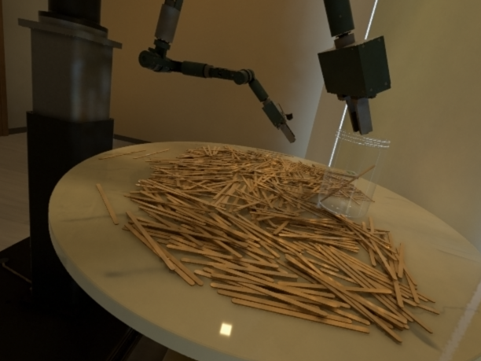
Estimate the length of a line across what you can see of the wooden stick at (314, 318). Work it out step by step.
Physical span ≈ 13.8 cm
Edge pixels: (231, 300), (370, 331)
Span in pixels = sqrt((370 - 231)^2 + (331 - 300)^2) = 142 px
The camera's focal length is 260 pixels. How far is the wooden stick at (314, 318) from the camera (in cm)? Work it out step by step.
Depth = focal length * physical span / span in pixels = 260 * 13.8 / 142 = 25.3 cm
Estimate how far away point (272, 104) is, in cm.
92.3
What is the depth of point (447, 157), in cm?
64.0
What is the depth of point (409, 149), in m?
0.827
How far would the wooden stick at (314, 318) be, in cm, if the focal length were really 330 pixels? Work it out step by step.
Depth = focal length * physical span / span in pixels = 330 * 13.8 / 142 = 32.1 cm
